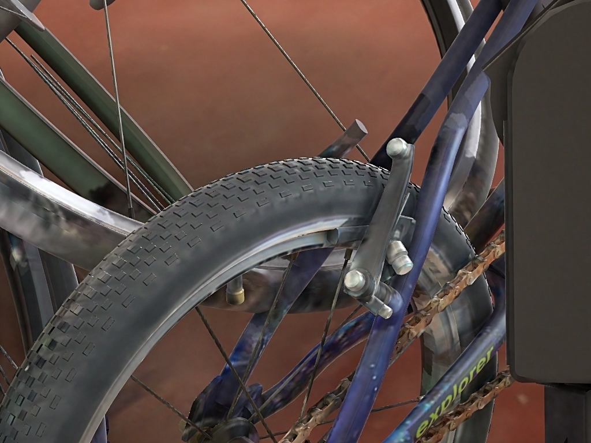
Could you check if the blue bike seen at x=472, y=330 is closer to the camera than 88 inches?
Yes.
Which is the far one, the wheel seen at x=59, y=222 or the surface at x=352, y=307?
The surface at x=352, y=307.
camera to the surface at x=328, y=356 distance pls
Roughly 41.5 inches.
how far is the blue bike seen at x=472, y=330 from the surface at x=198, y=117 in real life
Roughly 22.7 inches.
I want to know how far the surface at x=478, y=284 is from the camera.
Roughly 40.4 inches.
which of the surface at x=481, y=315 and the surface at x=223, y=319 does the camera see from farther away
The surface at x=223, y=319.
How far is the surface at x=53, y=149 from me, looking through this camera?
Roughly 41.8 inches.
Between the surface at x=328, y=356 and the wheel seen at x=59, y=222, how far is it?
Roughly 8.5 inches.
